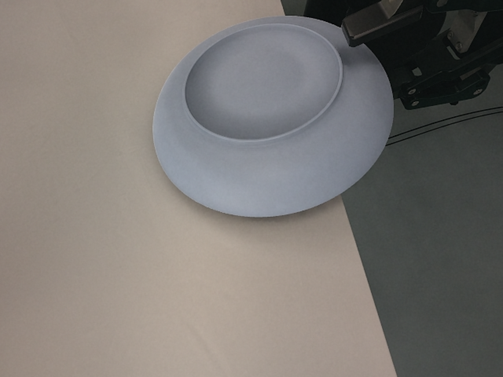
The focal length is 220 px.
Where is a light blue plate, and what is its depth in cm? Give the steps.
Position in the image: (245, 122)
Edges: (157, 154), (388, 78)
Apparent size = sqrt((388 - 157)**2 + (154 - 78)**2) = 243 px
True size ~ 17.3 cm
Depth = focal length * true size / apparent size = 220 * 17.3 / 243 = 15.7 cm
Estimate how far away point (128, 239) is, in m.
0.16
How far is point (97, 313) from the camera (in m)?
0.14
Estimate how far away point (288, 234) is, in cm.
15.5
